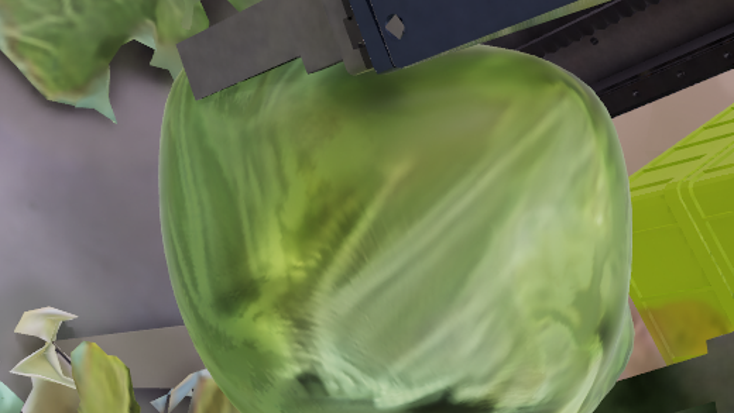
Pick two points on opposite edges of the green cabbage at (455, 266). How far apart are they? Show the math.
Real size ≈ 12.4 cm
Edge pixels: (173, 289), (632, 253)
Size in the image = √((632 − 173)² + (289 − 253)²) = 460 px
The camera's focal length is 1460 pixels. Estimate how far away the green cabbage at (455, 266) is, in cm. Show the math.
Depth = focal length × real size / size in the image = 1460 × 12.4 / 460 = 39.4 cm
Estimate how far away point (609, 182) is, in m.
0.383
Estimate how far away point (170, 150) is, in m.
0.416
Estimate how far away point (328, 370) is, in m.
0.370
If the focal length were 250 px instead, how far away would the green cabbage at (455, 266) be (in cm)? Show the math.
Depth = focal length × real size / size in the image = 250 × 12.4 / 460 = 6.7 cm
